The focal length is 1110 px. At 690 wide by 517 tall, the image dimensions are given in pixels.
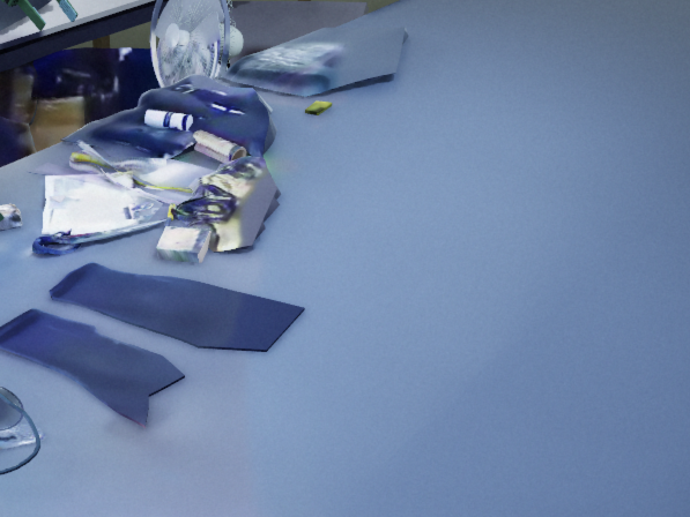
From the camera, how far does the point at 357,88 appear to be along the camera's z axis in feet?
10.580

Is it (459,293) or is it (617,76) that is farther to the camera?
(617,76)

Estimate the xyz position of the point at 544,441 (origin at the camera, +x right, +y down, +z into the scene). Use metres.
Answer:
(0.329, 0.302, 1.840)

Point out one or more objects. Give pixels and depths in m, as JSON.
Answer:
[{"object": "blue-grey cloth", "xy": [353, 47], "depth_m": 3.401}, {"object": "dark flat sheet", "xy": [148, 307], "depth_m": 2.109}]

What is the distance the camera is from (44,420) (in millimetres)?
1797

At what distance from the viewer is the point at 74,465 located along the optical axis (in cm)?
170.6

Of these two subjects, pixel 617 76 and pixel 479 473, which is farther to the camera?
pixel 617 76

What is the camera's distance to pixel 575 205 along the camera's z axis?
8.622ft

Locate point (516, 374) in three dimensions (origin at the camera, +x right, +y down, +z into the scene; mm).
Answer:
(306, 208, 2004)

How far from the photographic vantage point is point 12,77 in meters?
3.873

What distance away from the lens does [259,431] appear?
1812mm

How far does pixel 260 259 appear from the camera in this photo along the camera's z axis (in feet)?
7.587

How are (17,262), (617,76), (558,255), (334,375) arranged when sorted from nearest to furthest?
(334,375)
(17,262)
(558,255)
(617,76)

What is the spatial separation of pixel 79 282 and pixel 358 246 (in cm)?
59.9

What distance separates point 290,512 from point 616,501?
19.84 inches

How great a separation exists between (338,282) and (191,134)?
28.61 inches

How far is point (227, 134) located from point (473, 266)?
771 millimetres

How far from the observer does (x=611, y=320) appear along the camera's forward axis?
7.183ft
